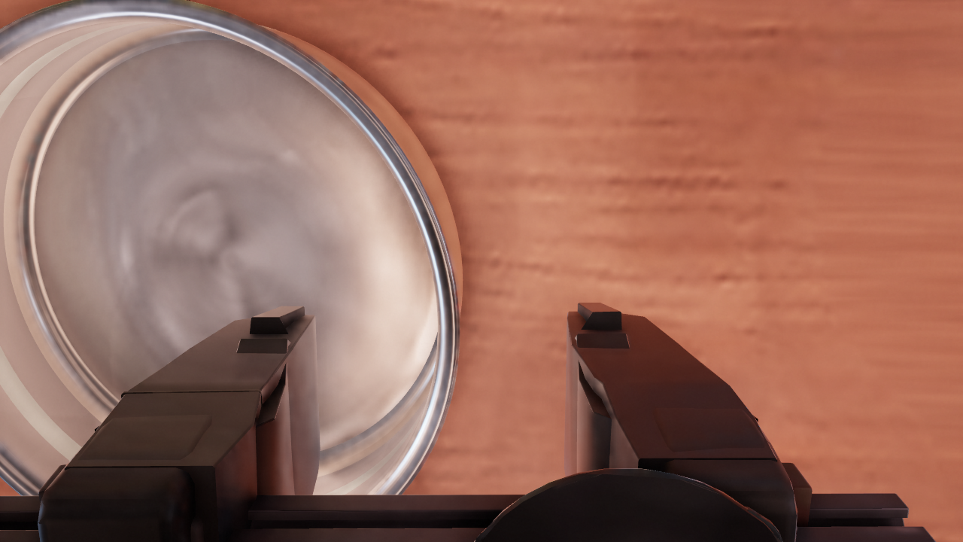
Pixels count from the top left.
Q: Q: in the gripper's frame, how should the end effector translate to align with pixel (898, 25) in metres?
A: Translate 0.069 m to the right and 0.050 m up.
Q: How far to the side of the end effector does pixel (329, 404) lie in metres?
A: My estimate is 0.023 m to the left.
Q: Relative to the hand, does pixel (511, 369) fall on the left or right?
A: right
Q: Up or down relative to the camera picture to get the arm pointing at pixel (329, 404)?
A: Move down in the image.
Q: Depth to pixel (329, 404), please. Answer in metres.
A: About 0.181 m from the camera.
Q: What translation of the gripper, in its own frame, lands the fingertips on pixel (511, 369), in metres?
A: The fingertips will meet pixel (511, 369) after a gripper-frame move of 0.011 m to the right, 0.012 m down and 0.035 m forward.
